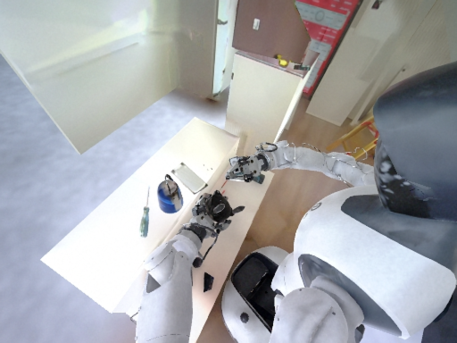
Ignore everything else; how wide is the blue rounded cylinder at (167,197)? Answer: 84mm
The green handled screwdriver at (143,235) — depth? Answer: 666mm
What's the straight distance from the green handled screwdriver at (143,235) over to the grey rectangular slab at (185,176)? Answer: 293mm
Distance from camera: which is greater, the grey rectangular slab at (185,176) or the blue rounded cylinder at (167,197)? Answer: the grey rectangular slab
